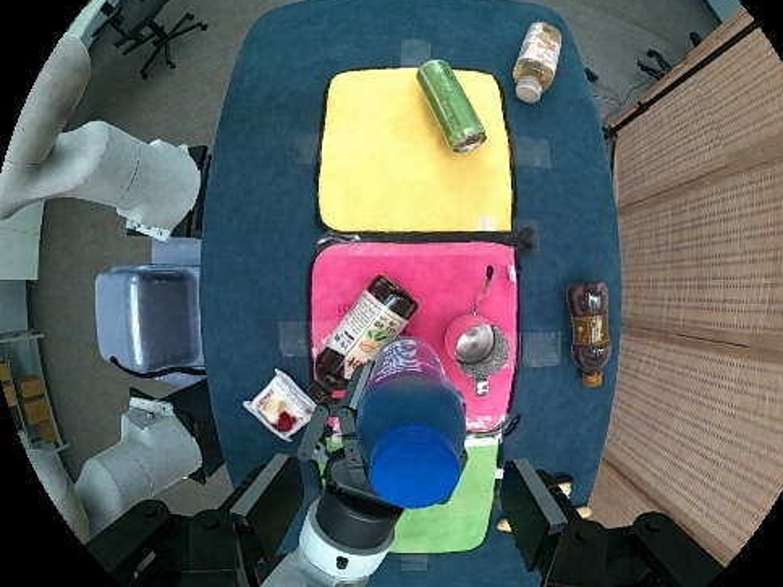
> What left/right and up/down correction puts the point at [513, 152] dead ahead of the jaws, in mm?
Roughly 158mm to the right and 271mm up.
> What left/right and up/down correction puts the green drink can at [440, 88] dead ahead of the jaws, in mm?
Roughly 42mm to the right and 342mm up.
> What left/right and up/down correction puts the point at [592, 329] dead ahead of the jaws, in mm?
Roughly 249mm to the right and 7mm up.
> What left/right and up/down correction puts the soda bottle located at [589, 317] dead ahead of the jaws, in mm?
Roughly 243mm to the right and 23mm up.
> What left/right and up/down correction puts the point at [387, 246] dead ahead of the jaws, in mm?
Roughly 32mm to the left and 121mm up.
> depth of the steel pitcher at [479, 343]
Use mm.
Estimated at 398mm.
